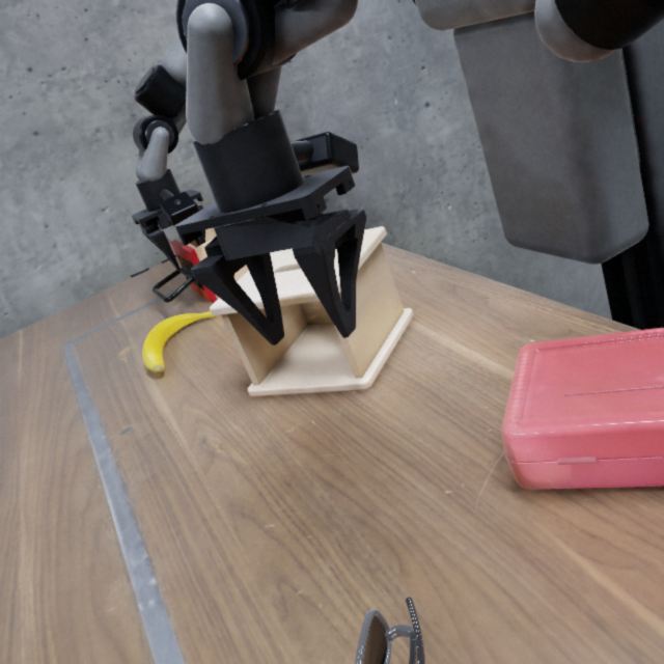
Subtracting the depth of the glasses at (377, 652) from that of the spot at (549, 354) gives six inches.
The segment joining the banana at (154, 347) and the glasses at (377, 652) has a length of twenty-four inches.
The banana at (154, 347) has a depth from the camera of thirty-seven inches.
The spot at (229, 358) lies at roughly thirty-four inches from the camera.
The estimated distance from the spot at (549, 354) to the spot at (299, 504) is nine inches.
